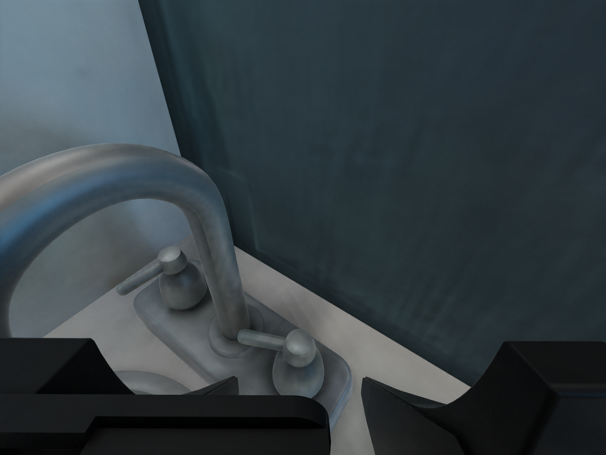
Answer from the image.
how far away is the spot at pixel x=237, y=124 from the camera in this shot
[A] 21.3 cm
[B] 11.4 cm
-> [A] 21.3 cm
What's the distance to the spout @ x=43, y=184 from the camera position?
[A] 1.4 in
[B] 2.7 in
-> [B] 2.7 in
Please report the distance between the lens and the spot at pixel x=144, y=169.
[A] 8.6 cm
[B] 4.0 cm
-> [A] 8.6 cm
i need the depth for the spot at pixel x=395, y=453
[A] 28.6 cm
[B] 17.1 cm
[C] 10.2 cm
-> [C] 10.2 cm
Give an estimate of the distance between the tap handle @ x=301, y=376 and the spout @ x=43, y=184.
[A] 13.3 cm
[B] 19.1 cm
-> [A] 13.3 cm
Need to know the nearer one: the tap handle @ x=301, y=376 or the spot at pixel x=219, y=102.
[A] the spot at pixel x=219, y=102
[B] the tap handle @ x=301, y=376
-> [B] the tap handle @ x=301, y=376
